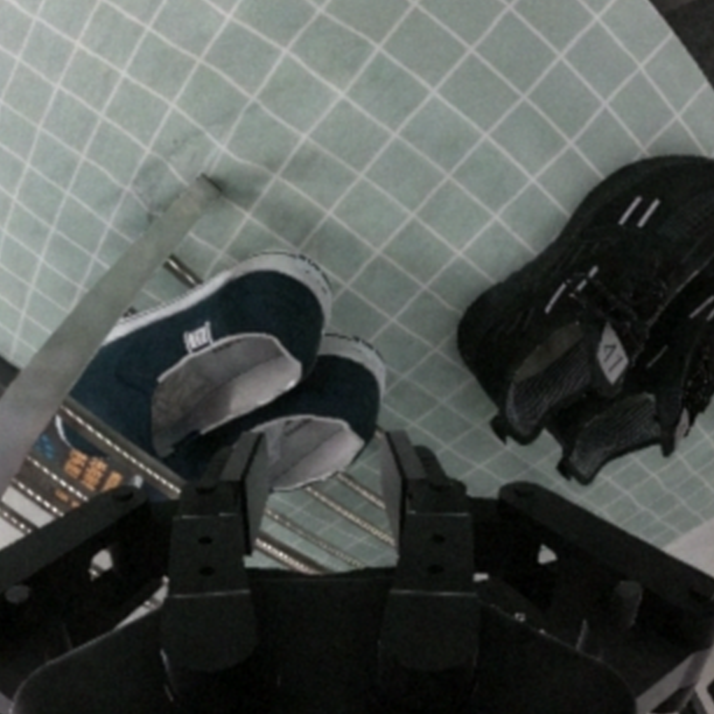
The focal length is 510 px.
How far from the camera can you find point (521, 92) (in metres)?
0.299

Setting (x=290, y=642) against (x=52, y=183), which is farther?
(x=52, y=183)

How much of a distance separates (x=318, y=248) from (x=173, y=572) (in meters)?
0.334

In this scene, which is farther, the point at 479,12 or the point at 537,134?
the point at 537,134

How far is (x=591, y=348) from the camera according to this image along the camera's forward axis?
11.38 inches

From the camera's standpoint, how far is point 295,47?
293 mm

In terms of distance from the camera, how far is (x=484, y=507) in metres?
0.112

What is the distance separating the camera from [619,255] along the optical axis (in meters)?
0.306

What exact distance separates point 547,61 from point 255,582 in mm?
342

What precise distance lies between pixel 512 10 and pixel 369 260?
8.31 inches

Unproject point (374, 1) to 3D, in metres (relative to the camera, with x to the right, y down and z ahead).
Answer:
(0.013, -0.225, 0.270)

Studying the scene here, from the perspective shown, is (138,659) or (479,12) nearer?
(138,659)

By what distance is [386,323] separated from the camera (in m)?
0.420

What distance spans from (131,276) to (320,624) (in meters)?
0.218

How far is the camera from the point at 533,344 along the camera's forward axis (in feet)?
1.084

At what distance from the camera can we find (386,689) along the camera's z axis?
0.054 metres

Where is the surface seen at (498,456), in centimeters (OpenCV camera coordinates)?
(14.5, 10.3, 51.0)
